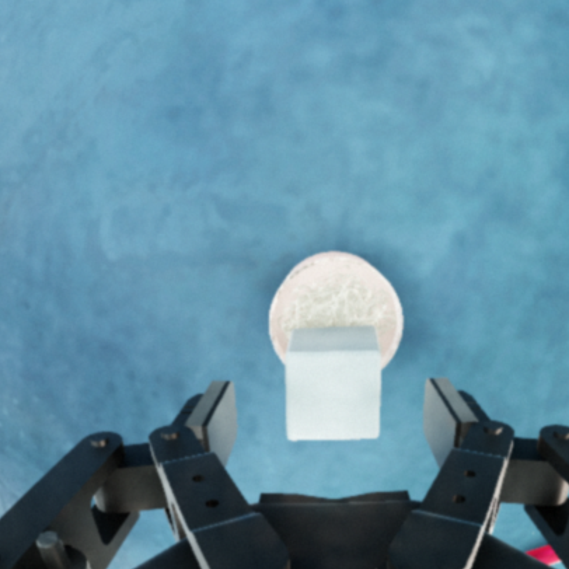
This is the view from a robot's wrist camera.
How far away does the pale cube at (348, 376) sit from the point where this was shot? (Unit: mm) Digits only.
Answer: 163
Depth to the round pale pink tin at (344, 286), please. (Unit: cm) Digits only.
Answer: 19.3
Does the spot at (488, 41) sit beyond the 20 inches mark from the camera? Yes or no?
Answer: No.
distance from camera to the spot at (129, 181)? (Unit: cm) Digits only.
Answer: 23.1
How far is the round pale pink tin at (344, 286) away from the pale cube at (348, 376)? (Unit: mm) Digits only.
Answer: 45
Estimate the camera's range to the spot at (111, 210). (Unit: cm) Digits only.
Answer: 23.4
